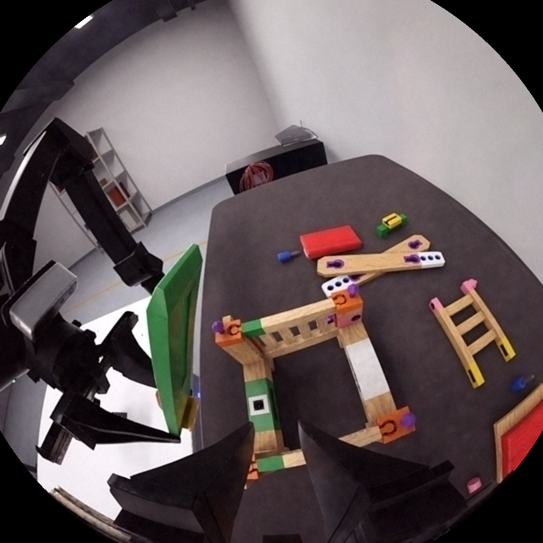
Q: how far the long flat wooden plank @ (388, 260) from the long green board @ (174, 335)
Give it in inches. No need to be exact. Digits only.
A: 15
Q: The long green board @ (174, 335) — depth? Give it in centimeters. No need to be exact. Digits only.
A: 7
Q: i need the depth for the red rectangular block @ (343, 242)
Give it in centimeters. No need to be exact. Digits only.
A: 42
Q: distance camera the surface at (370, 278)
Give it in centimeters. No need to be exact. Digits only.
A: 36
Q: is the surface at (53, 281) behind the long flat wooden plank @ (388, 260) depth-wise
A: No.
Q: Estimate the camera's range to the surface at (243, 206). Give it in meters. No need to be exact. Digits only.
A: 0.71
